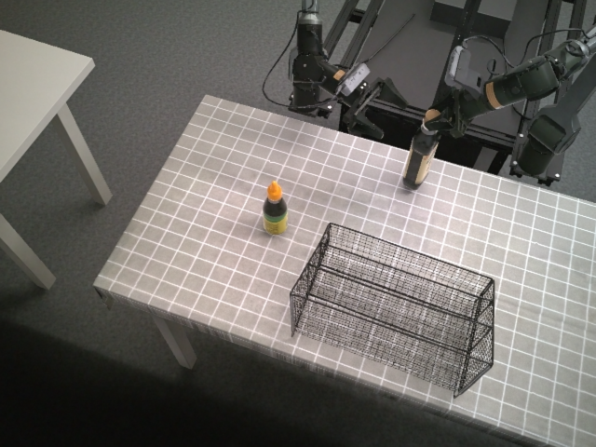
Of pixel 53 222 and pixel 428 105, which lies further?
pixel 53 222

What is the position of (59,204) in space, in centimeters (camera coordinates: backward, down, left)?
(-217.2, -7.5, 94.4)

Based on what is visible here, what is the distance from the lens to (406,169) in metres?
1.281

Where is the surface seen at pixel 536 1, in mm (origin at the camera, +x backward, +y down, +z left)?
(-1746, -706, -759)

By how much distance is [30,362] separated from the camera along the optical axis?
1.853 metres

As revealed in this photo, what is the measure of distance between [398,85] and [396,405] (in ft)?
3.342

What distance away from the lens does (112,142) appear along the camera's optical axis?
7.651ft

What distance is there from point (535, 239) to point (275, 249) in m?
0.612

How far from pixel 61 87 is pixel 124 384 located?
0.962 m

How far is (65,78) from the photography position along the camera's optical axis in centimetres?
152.5

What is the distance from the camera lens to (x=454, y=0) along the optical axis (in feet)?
5.364

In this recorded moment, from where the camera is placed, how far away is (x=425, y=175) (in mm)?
1296

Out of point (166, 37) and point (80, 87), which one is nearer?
point (80, 87)

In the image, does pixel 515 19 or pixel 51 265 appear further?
pixel 51 265

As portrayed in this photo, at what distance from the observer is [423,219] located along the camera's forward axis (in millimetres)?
1313

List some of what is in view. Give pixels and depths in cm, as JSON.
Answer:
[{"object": "black wire rack", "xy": [472, 380], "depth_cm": 97.5}, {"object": "tall dark seasoning bottle", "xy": [425, 138], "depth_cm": 116.6}]

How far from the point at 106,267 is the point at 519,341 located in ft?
2.995

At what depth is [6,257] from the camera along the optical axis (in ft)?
6.728
